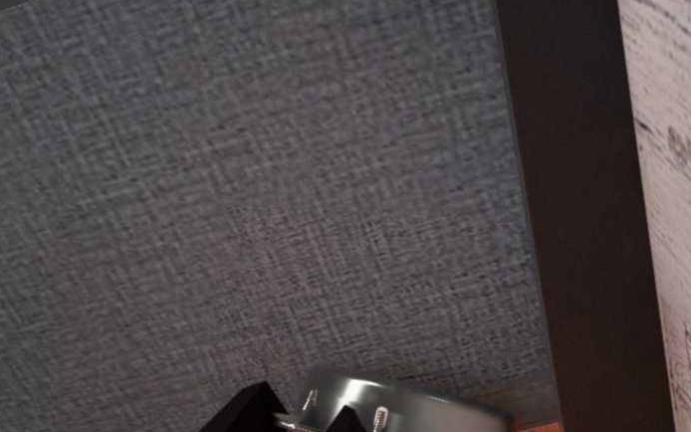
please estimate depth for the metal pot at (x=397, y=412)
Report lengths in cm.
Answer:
Close to 30.4 centimeters.
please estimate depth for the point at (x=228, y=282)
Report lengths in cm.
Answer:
Close to 37.6 centimeters.
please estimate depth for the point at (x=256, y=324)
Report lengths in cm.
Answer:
Close to 38.7 centimeters.
